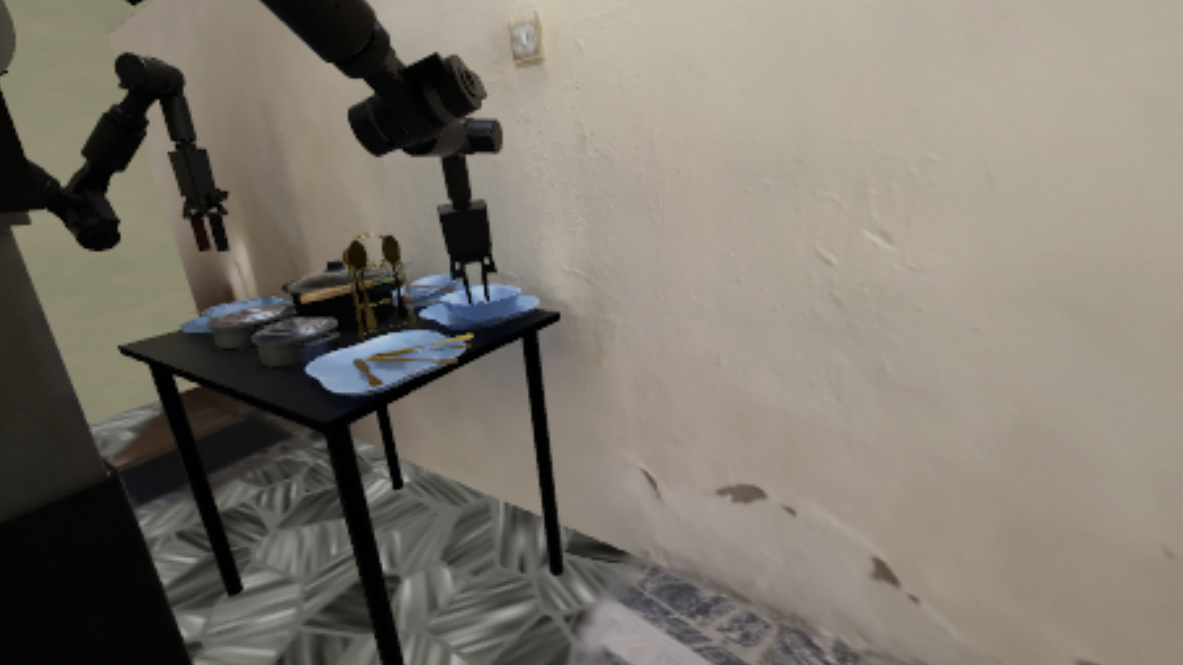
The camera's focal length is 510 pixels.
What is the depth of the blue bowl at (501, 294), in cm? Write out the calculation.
True size ≈ 15.7 cm
Edges: (442, 303), (512, 303)
Apparent size = 512 - 442 = 70 px
Depth = focal length × true size / apparent size = 510 × 15.7 / 70 = 114.4 cm
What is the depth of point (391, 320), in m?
1.246
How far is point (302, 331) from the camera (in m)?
0.984
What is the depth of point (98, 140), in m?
0.999
